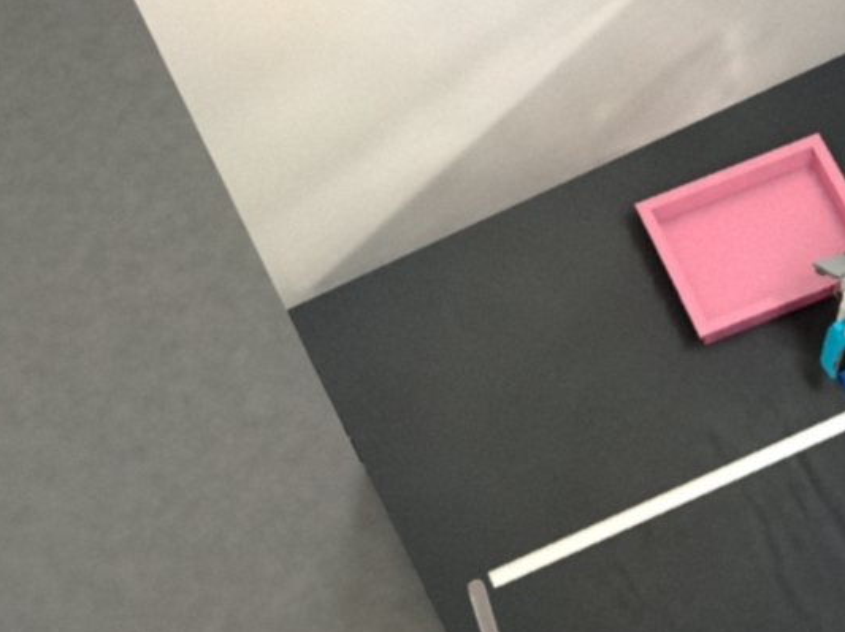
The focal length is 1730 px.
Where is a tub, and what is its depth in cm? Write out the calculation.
Pixel: (755, 233)
Opposite edges: (733, 166), (790, 311)
Span in pixels = √((790 − 733)² + (311 − 166)²) = 156 px
True span ≈ 29.3 cm
Depth = focal length × true span ÷ span in pixels = 1730 × 29.3 ÷ 156 = 324.9 cm
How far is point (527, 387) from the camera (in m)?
3.090
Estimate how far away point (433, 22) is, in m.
2.734
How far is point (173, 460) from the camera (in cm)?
395.7
